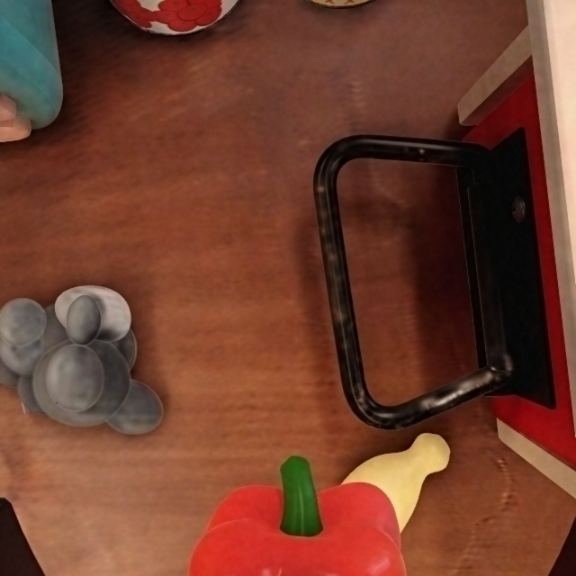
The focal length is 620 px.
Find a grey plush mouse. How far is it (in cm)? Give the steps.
Pixel: (78, 379)
Endpoints: (81, 286), (81, 427)
Size in pixels = 427 − 286 = 141 px
Real size ≈ 5.1 cm
Depth = focal length × real size ÷ size in pixels = 620 × 5.1 ÷ 141 = 22.4 cm
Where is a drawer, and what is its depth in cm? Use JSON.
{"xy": [519, 202], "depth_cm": 18.9}
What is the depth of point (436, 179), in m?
0.25
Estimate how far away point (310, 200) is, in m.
0.25
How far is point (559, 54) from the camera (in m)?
0.15
